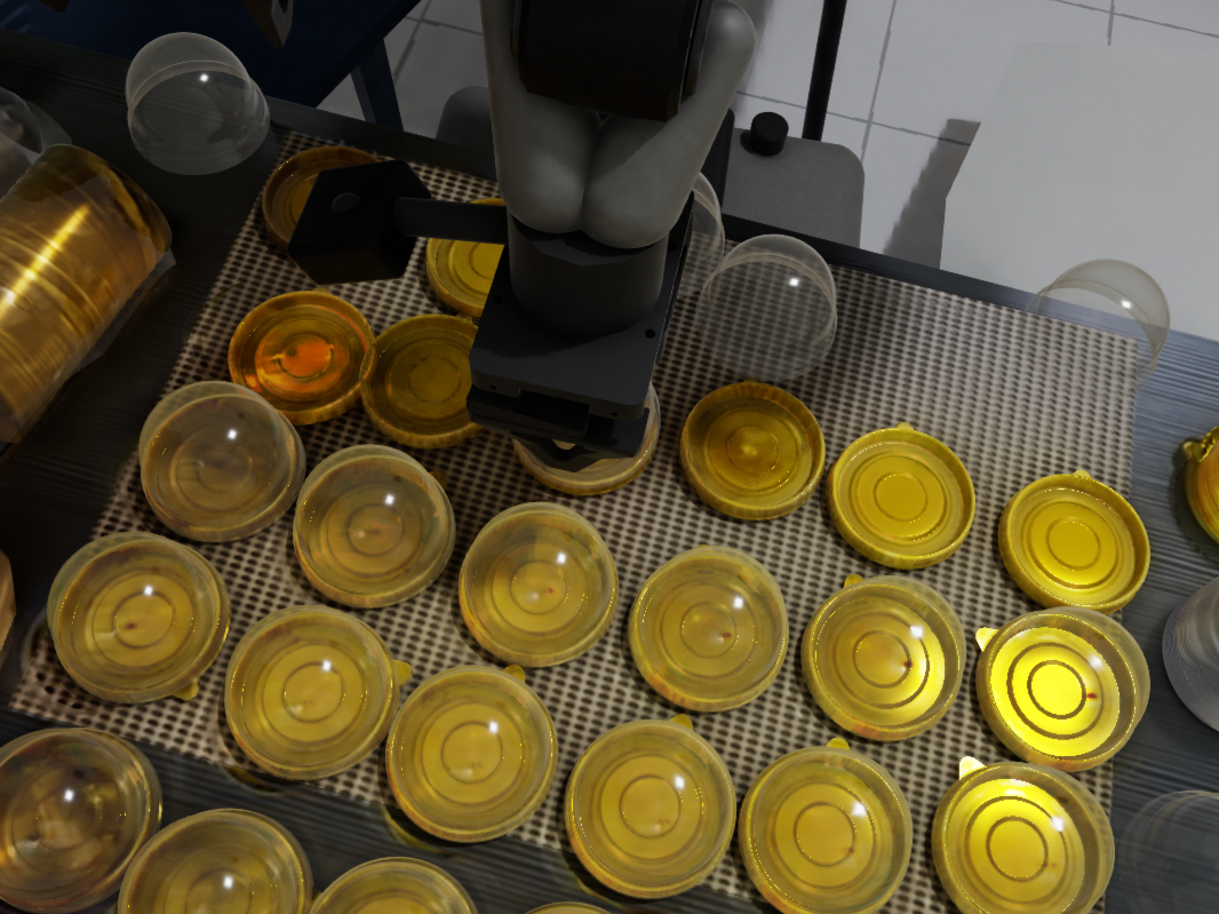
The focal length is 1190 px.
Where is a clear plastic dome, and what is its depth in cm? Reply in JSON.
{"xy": [201, 119], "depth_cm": 58.3}
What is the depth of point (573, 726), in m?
0.498
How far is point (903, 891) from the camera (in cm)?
47.9
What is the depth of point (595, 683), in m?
0.506
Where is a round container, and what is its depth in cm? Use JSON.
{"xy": [781, 820], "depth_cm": 44.8}
